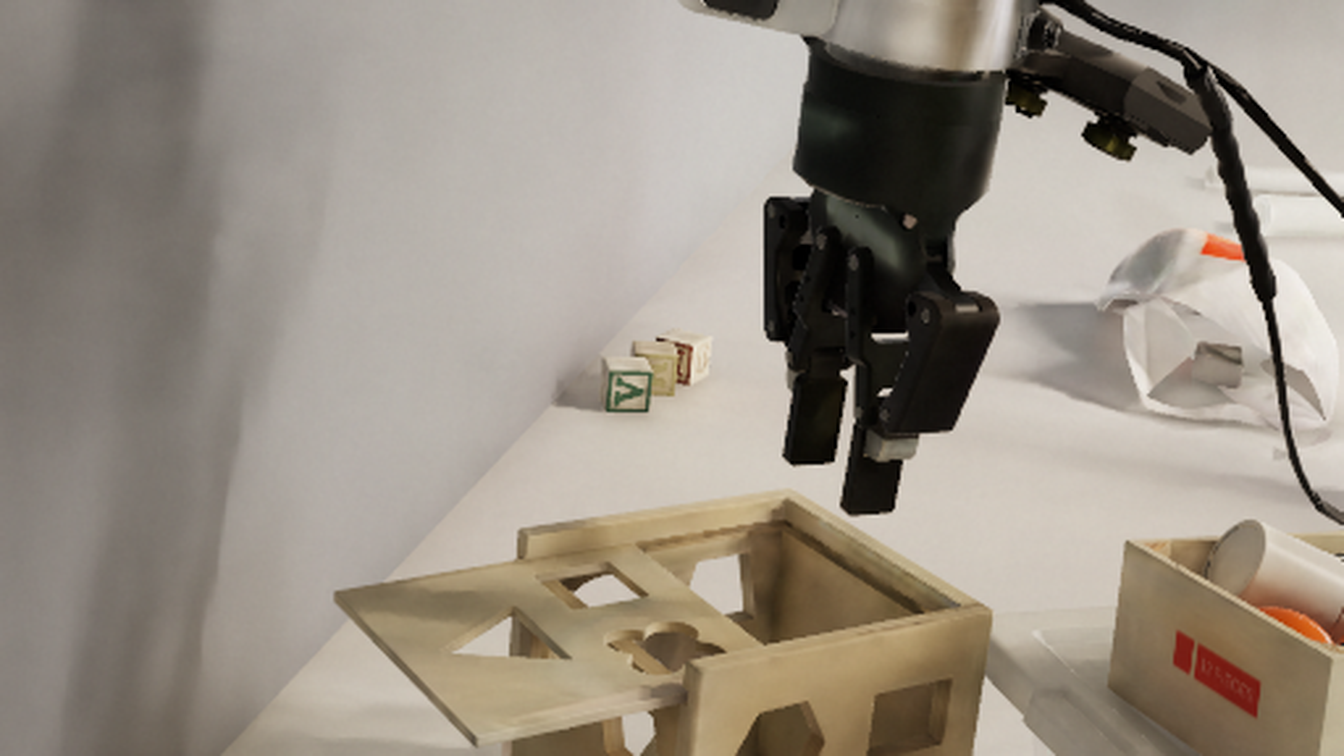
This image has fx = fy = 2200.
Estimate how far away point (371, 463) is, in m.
1.126
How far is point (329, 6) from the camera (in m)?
0.969
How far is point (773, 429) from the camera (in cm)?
146.6
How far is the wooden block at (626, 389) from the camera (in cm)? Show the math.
Physical span ≈ 3.7 cm
Endpoints: (626, 357), (626, 412)
Span in pixels = 412 - 357 = 55 px
Depth = focal length × physical span / span in pixels = 2200 × 3.7 / 55 = 148.0 cm
